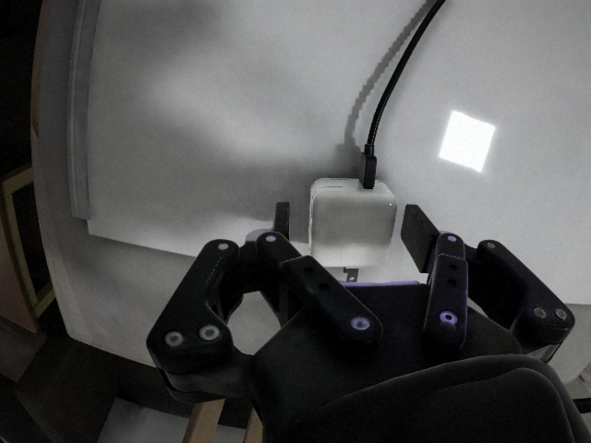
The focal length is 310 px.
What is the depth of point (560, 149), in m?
0.161
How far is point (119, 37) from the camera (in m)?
0.132
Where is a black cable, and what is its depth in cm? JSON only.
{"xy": [397, 75], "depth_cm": 13.6}
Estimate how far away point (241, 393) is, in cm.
7.4
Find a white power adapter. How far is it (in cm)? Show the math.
Pixel: (365, 221)
Endpoints: (308, 228), (392, 232)
Span in pixels = sqrt((392 - 308)**2 + (232 - 228)**2) = 84 px
Actual span ~ 4.5 cm
Distance from the camera = focal length * actual span / span in pixels = 310 * 4.5 / 84 = 16.6 cm
